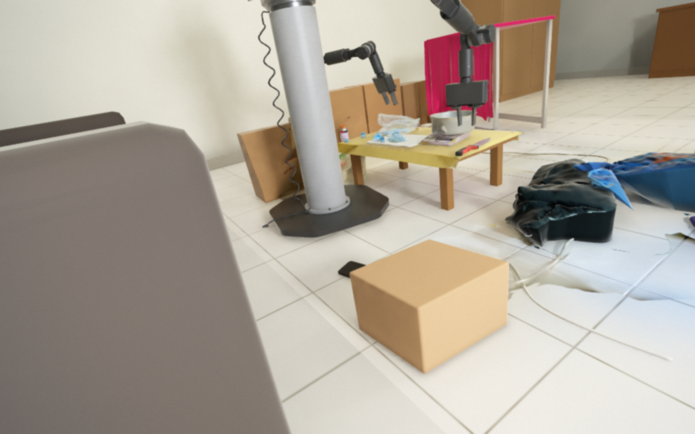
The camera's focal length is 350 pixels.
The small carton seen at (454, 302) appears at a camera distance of 70.7 cm.
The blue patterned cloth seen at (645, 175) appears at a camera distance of 116.1 cm.
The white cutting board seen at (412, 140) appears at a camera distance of 164.6 cm.
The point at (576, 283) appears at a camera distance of 92.4 cm.
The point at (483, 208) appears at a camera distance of 143.6 cm.
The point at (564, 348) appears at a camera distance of 73.8 cm.
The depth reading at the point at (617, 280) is 90.9 cm.
